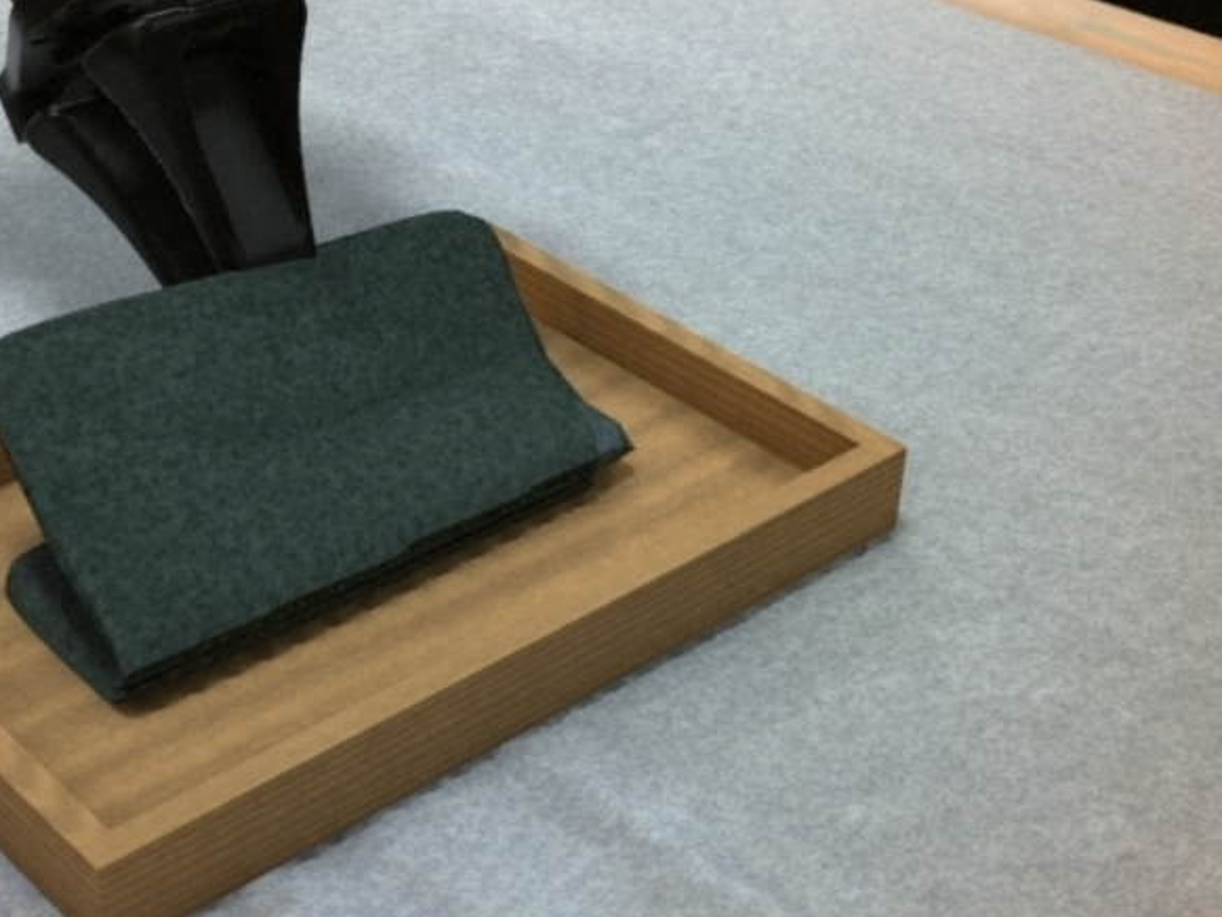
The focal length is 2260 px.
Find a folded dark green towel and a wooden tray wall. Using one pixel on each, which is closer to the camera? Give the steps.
Folded dark green towel: pixel (371, 434), depth ≈ 54.9 cm
Wooden tray wall: pixel (629, 324), depth ≈ 62.4 cm
Compare the depths: 54.9 < 62.4
Closer: folded dark green towel
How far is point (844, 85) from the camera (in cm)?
81.5
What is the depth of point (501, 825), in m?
0.492
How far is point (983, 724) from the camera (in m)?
0.521
